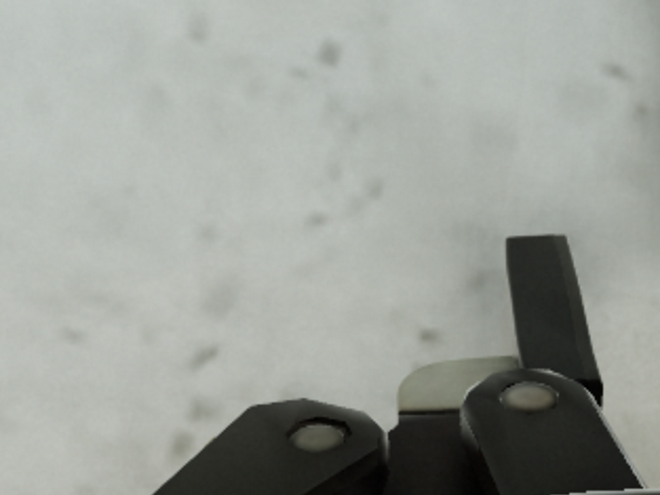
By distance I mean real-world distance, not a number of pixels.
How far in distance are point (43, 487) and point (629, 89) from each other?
0.277ft

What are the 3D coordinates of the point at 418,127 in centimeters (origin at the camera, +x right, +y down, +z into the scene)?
(1.0, -1.4, 17.0)

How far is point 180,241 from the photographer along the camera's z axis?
167mm

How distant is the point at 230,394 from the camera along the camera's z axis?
0.18 m

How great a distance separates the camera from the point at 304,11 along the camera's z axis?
0.528 ft

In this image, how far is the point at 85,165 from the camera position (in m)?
0.16

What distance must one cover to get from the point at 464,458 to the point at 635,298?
0.07m

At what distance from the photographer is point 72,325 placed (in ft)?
0.55

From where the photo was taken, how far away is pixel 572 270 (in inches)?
6.13

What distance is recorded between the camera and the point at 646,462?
197 mm

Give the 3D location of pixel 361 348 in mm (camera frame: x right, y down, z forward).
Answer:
(4, 12, 179)

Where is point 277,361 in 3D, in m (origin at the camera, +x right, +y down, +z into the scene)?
(-0.006, 0.014, 0.176)

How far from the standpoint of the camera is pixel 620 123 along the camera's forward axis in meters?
0.18

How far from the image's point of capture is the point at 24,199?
16.1 cm
